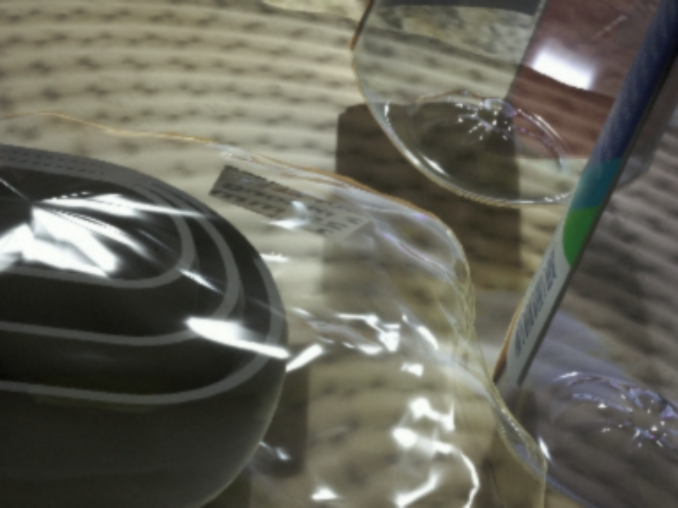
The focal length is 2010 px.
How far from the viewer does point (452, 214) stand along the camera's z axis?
1.399 ft

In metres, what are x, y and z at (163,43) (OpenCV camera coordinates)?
(-0.039, -0.047, 0.447)

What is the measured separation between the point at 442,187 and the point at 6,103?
0.095m

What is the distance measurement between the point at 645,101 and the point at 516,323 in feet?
0.196

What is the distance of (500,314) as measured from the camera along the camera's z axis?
402 mm

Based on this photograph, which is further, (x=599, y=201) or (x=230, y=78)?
(x=230, y=78)

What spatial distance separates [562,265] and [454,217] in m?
0.088

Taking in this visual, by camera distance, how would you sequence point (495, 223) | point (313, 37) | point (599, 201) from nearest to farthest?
point (599, 201) < point (495, 223) < point (313, 37)

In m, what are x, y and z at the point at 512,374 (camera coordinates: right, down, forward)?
(0.030, 0.021, 0.351)

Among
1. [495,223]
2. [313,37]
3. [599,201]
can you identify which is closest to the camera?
[599,201]

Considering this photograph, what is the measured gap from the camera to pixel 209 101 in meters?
0.433

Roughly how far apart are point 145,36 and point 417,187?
2.78 inches

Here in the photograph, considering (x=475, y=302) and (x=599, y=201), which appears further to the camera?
(x=475, y=302)

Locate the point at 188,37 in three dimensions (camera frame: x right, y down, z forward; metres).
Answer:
(-0.034, -0.049, 0.452)

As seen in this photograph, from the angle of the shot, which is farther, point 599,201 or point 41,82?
point 41,82

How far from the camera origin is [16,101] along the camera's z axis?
0.410 meters

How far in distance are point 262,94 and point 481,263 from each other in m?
0.065

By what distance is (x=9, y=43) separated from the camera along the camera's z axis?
0.426 metres

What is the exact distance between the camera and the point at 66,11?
444 mm

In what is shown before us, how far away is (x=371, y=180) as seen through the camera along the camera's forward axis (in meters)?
0.428

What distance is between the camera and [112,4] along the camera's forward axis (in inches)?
17.86

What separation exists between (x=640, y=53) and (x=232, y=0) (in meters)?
0.160

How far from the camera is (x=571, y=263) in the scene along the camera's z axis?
336 millimetres
